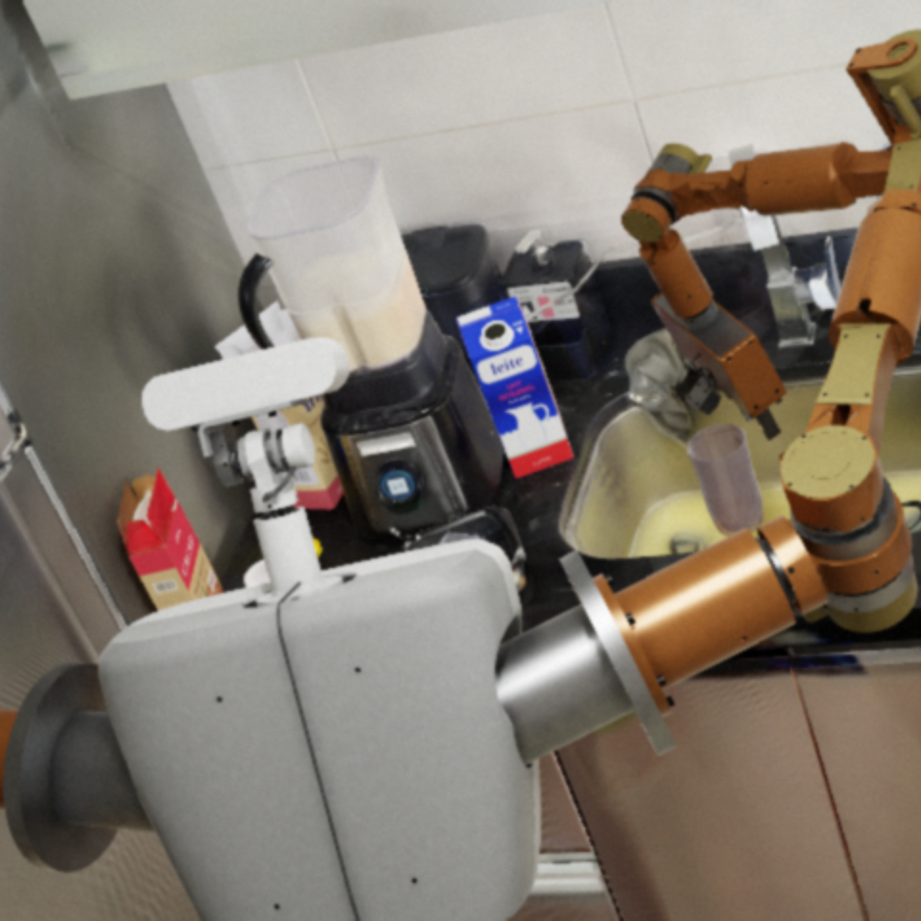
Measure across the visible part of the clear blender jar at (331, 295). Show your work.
Real size ≈ 27.6 cm
Opposite edges: (286, 172), (372, 408)
Size in pixels = √((372 - 286)² + (408 - 172)²) = 251 px
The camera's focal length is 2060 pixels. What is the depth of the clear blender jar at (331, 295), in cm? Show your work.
Distance from the camera = focal length × real size / size in pixels = 2060 × 27.6 / 251 = 226.5 cm
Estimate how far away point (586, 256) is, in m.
2.533
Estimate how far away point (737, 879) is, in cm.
234.2
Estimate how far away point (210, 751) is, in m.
1.530
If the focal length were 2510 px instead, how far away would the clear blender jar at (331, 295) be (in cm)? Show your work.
Distance from the camera = focal length × real size / size in pixels = 2510 × 27.6 / 251 = 276.0 cm
